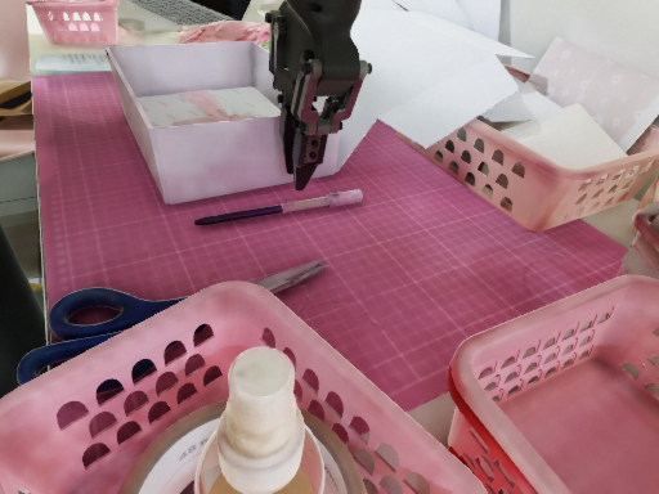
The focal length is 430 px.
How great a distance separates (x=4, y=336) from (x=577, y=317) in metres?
0.69

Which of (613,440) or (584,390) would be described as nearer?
(613,440)

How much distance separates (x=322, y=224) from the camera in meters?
0.37

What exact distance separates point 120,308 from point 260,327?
109mm

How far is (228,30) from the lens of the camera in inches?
29.08

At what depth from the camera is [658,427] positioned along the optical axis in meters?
0.24

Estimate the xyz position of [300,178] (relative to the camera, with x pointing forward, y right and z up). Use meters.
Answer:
(0.338, -0.023, 0.054)

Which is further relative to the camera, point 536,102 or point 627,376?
point 536,102

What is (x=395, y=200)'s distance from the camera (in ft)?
1.36

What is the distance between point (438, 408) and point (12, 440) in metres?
0.20

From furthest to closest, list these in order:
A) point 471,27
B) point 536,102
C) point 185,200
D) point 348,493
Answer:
1. point 471,27
2. point 536,102
3. point 185,200
4. point 348,493

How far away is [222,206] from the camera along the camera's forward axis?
37.7 centimetres

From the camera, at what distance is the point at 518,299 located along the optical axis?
32.2cm

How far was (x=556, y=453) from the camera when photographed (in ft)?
0.73

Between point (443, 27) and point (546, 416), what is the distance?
1.589ft

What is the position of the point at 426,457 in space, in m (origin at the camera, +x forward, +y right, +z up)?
(0.161, 0.037, -0.079)

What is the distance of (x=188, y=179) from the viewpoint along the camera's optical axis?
0.36m
